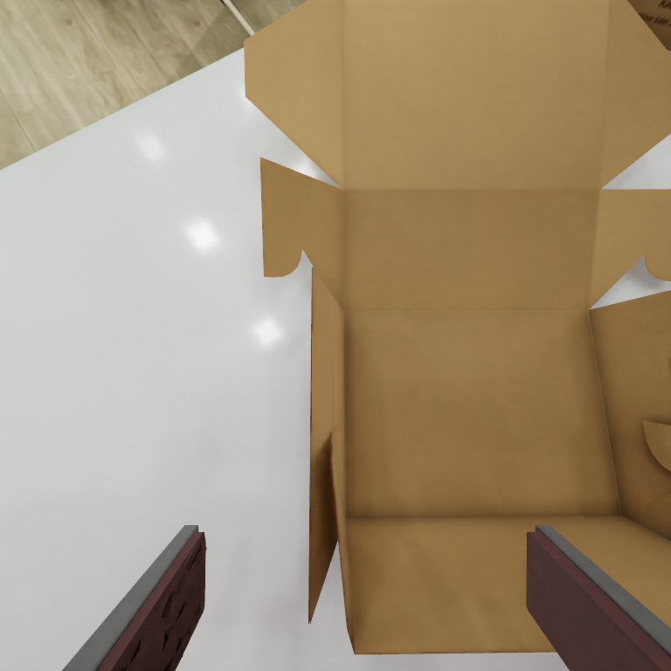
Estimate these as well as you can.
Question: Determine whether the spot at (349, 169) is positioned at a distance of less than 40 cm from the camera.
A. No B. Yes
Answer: B

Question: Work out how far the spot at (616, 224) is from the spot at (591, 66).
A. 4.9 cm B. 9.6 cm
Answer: B

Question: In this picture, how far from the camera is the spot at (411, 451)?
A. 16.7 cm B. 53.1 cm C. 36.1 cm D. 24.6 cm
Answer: A

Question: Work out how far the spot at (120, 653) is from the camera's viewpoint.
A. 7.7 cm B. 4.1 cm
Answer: B

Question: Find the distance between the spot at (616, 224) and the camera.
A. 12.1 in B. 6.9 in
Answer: B

